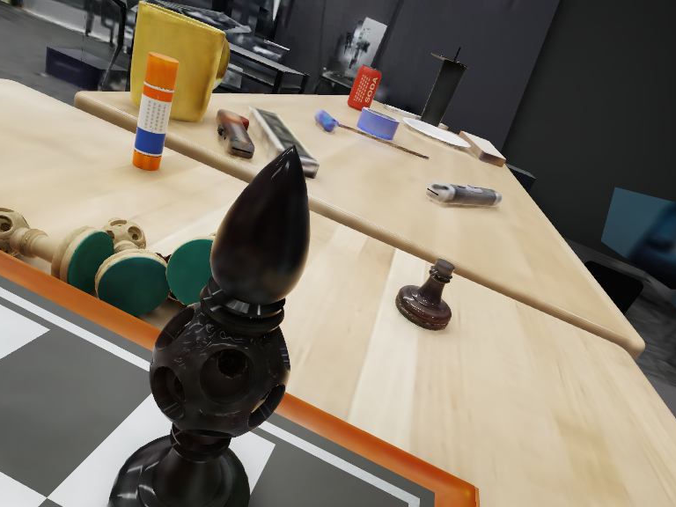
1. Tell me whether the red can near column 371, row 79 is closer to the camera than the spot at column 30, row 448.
no
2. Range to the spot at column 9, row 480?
About 9.2 cm from the camera.
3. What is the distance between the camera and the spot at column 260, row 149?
Somewhere near 47.6 cm.
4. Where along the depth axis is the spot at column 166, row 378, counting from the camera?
It's 7.5 cm away.
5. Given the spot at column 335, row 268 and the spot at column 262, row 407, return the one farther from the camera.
The spot at column 335, row 268 is further away.
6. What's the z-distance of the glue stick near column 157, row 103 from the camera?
Depth: 29.3 cm.
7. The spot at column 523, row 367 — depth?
The camera is 25.9 cm from the spot at column 523, row 367.
